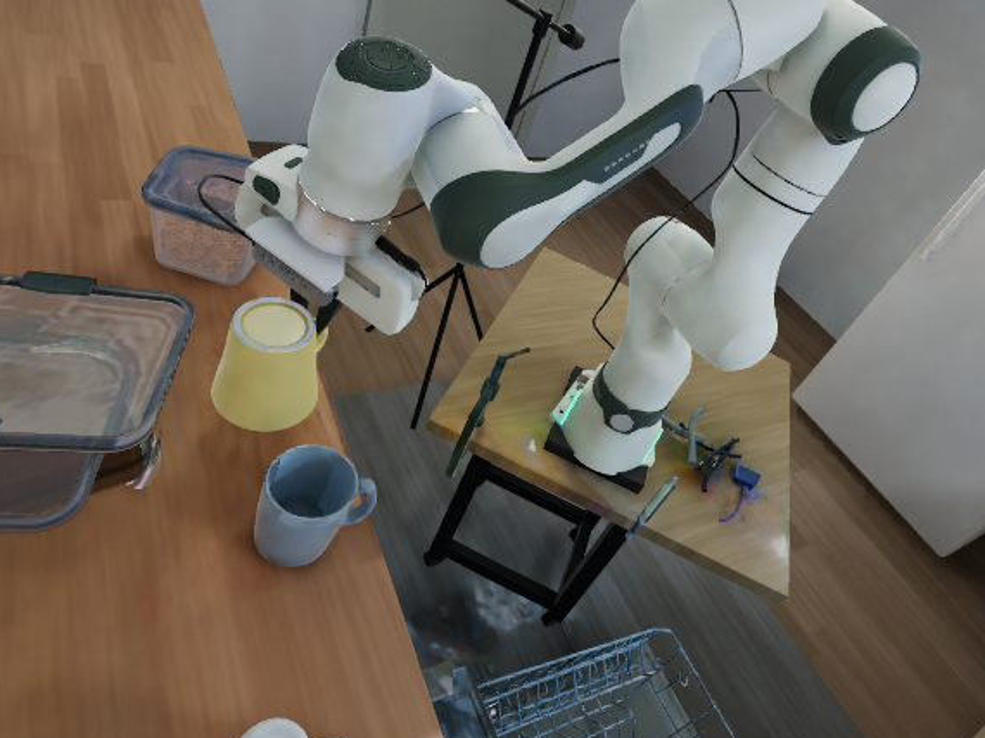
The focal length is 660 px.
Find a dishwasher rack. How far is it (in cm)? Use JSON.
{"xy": [505, 726], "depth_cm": 90.1}
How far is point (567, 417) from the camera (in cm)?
107.7
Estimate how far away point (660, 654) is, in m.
1.724
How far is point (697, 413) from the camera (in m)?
1.208
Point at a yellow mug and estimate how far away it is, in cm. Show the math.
Location: (260, 348)
Edge pixels: (253, 430), (291, 300)
Apparent size = sqrt((291 - 253)^2 + (430 - 300)^2) = 135 px
Actual size ≈ 13.9 cm
Distance = focal length * actual size / apparent size = 660 * 13.9 / 135 = 68.0 cm
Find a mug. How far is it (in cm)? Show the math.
Location: (308, 522)
Edge pixels: (257, 550), (348, 459)
Apparent size = sqrt((348 - 257)^2 + (550 - 459)^2) = 129 px
Actual size ≈ 12.1 cm
Distance = focal length * actual size / apparent size = 660 * 12.1 / 129 = 61.9 cm
